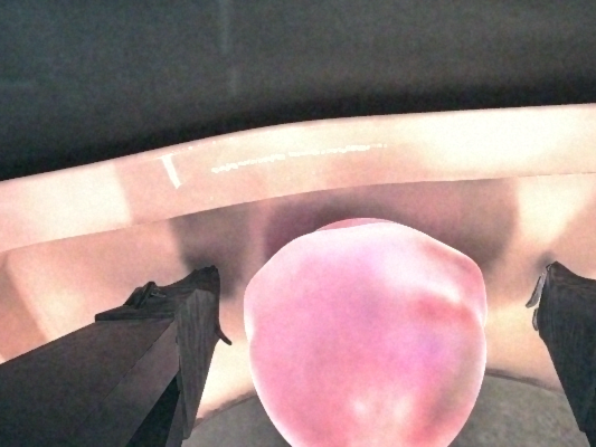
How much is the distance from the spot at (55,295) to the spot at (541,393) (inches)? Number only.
4.2
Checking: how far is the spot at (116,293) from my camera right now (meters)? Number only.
0.157
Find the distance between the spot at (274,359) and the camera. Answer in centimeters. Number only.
12.5
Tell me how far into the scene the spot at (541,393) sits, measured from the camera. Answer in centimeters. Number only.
17.7
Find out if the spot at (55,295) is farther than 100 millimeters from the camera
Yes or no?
Yes
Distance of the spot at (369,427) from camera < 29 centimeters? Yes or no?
Yes
